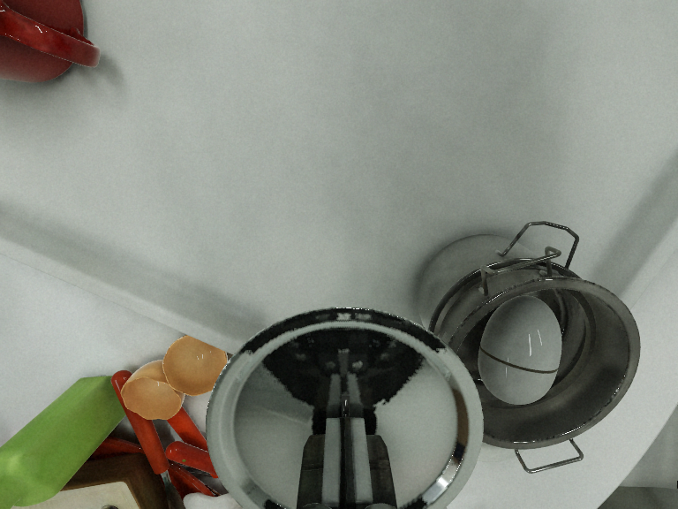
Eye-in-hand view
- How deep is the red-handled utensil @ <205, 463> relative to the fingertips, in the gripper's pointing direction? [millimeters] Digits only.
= 140
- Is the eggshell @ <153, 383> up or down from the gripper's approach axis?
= down
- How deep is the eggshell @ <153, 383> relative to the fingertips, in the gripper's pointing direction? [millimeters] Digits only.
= 159
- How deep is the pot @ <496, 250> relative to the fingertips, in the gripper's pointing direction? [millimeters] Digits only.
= 99
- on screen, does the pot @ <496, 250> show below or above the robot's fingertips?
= above
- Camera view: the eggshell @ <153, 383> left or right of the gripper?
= left
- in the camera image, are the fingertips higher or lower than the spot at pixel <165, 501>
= higher
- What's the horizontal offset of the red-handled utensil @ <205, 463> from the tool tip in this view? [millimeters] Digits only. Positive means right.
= -109
